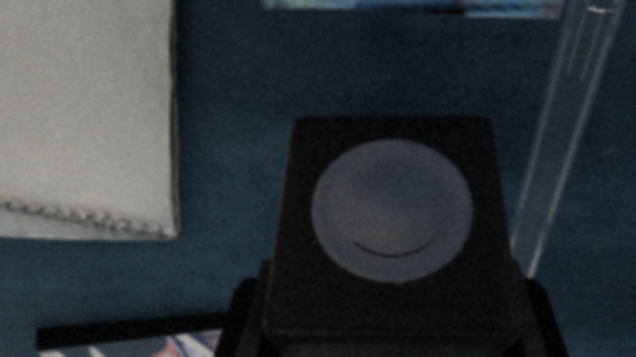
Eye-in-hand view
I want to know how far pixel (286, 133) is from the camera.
21.6 cm
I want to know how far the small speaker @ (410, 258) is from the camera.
10.7 cm
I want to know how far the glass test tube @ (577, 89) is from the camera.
16.3 cm
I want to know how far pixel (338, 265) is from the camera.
10.9 cm
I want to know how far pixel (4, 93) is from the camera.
20.2 cm
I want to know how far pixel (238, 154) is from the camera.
22.8 cm
